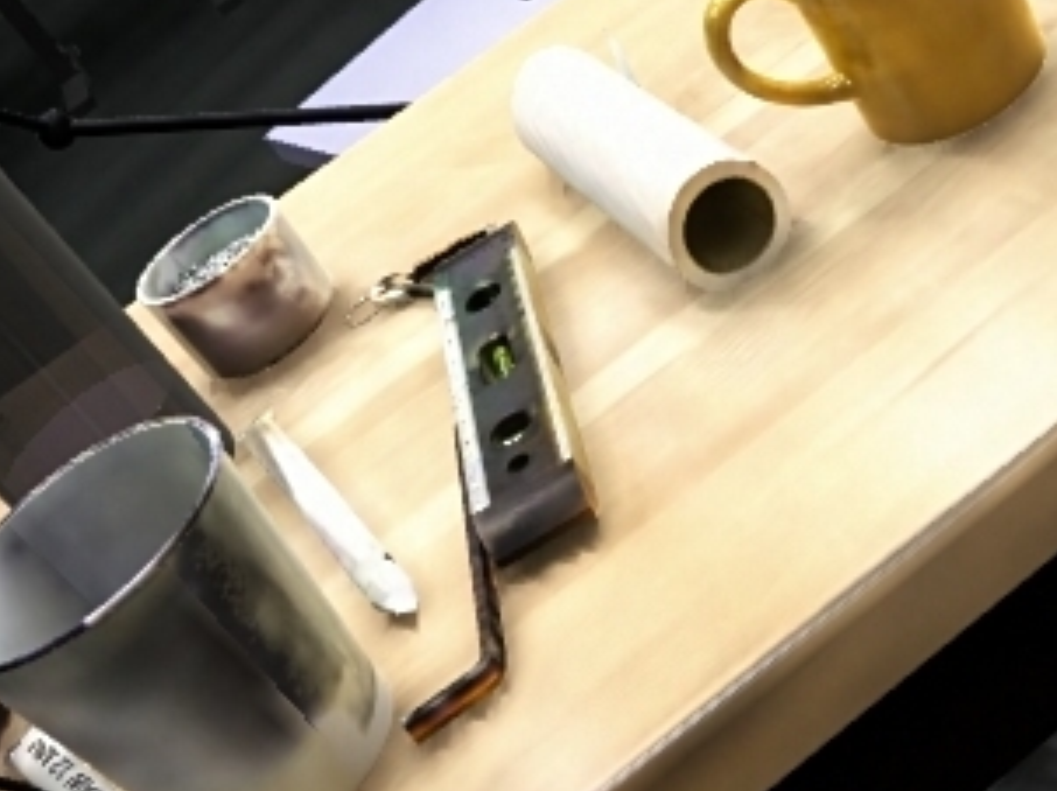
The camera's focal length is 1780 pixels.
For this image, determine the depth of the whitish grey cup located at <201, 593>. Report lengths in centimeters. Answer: about 52.7 cm
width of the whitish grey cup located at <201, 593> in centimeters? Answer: about 9.1 cm
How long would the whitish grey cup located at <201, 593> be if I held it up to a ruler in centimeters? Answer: about 14.6 cm
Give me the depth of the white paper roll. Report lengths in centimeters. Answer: about 70.7 cm
